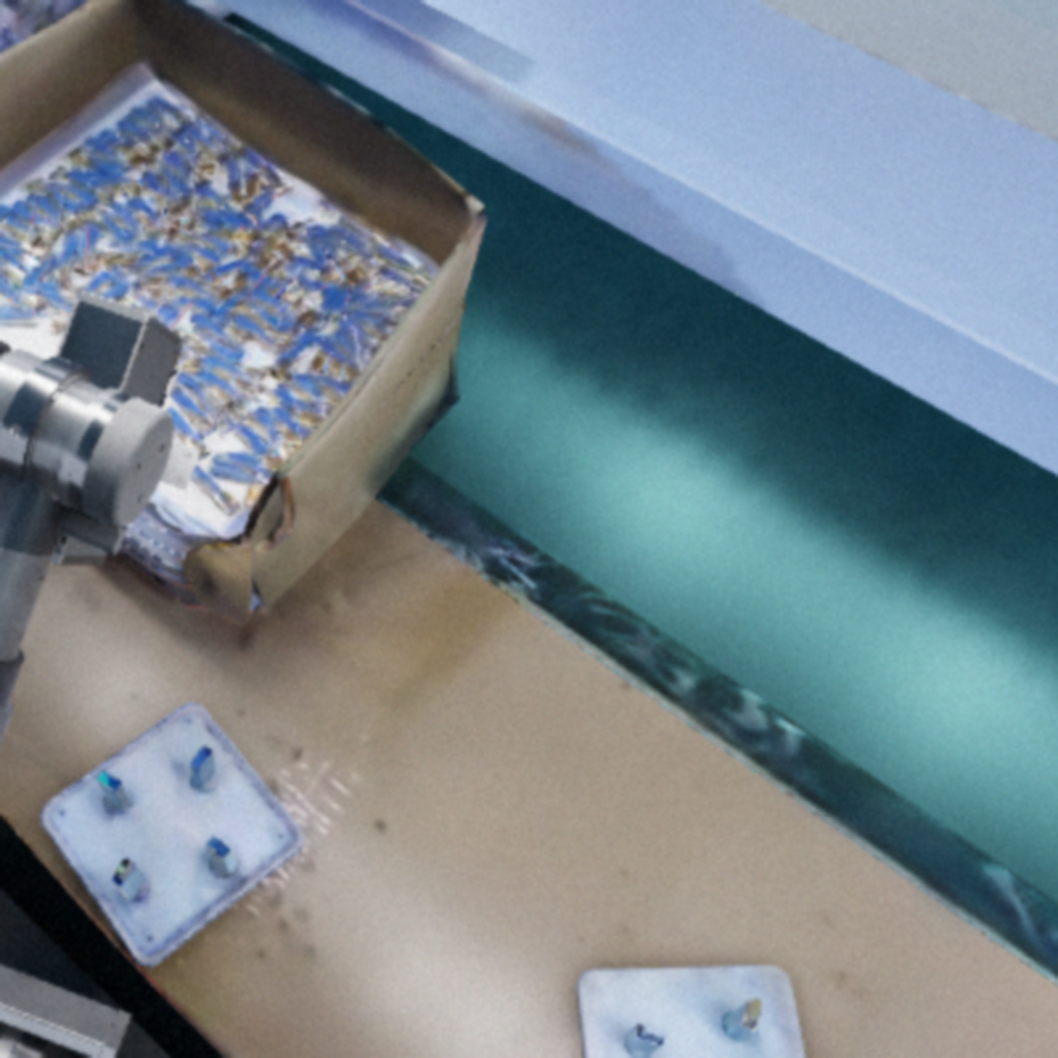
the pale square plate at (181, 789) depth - 910 millimetres
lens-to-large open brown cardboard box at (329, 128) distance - 988 millimetres
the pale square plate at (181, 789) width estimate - 146 millimetres
